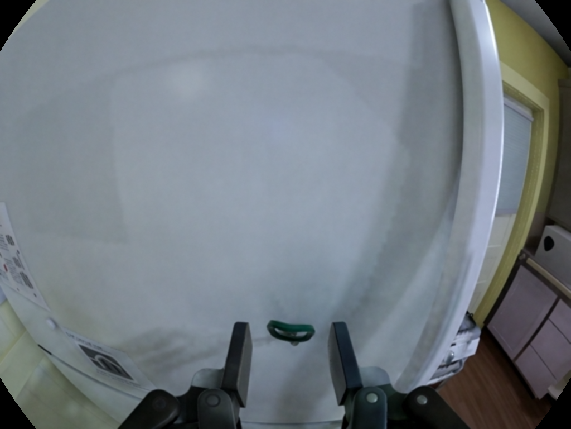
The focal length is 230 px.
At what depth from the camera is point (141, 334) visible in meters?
0.154

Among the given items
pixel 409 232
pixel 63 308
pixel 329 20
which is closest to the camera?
pixel 329 20

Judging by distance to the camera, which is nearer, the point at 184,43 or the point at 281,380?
the point at 184,43

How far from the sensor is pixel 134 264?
0.125 m

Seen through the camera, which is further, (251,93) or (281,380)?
(281,380)

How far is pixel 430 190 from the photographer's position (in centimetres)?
10.9

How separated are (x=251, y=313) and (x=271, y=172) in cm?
9.2

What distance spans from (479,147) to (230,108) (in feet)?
0.402

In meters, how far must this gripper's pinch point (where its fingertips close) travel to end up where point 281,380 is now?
0.119

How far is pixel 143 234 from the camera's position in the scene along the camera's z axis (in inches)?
4.61

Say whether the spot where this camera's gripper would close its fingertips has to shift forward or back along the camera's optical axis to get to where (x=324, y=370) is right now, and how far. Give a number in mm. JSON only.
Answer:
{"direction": "forward", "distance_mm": 64}

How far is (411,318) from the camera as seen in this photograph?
14.6 cm

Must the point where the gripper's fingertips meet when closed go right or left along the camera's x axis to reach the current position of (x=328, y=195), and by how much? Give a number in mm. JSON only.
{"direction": "right", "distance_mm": 19}

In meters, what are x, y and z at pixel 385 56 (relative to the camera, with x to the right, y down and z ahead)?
(0.048, -0.077, 0.084)

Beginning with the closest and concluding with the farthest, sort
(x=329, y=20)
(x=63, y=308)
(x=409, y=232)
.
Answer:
(x=329, y=20)
(x=409, y=232)
(x=63, y=308)

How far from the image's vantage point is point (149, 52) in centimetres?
8.0

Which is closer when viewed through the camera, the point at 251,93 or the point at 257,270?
the point at 251,93

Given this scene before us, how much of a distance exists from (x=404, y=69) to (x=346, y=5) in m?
0.044

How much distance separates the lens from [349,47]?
0.273ft

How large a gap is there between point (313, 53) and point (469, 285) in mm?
150

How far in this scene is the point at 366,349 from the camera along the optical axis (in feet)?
0.517

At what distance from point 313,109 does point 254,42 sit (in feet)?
0.142

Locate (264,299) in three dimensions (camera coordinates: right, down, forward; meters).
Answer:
(-0.013, 0.052, 0.133)

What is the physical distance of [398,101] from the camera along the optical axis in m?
0.092

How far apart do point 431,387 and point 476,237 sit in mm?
80

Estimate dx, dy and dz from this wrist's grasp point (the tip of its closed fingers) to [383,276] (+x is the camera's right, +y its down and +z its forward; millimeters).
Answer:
(59, -21, 25)

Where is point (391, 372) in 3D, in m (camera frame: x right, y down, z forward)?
(0.111, 0.166, 0.178)
